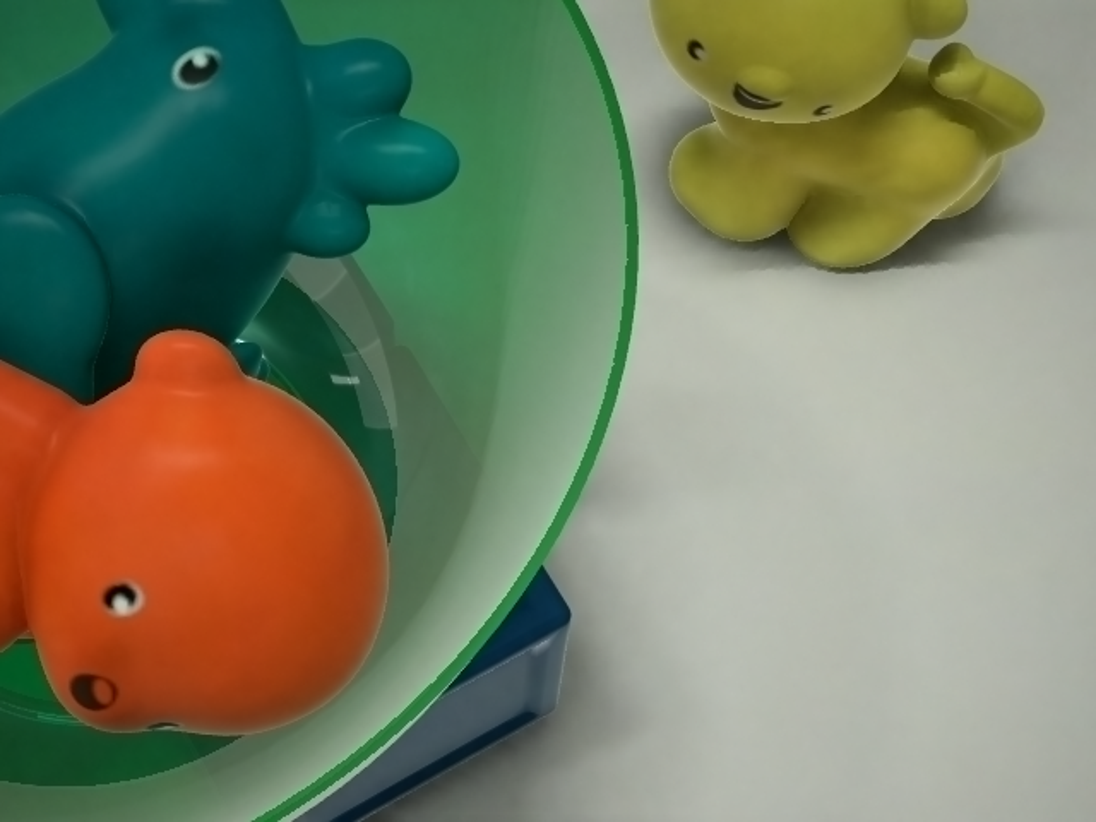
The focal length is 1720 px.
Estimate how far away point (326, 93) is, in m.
0.23
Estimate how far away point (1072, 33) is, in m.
0.38
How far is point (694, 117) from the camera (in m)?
0.36
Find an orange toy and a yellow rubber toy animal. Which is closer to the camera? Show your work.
Orange toy: pixel (120, 528), depth ≈ 19.7 cm
Yellow rubber toy animal: pixel (838, 127), depth ≈ 31.6 cm
Depths: 19.7 < 31.6
Closer to the camera: orange toy
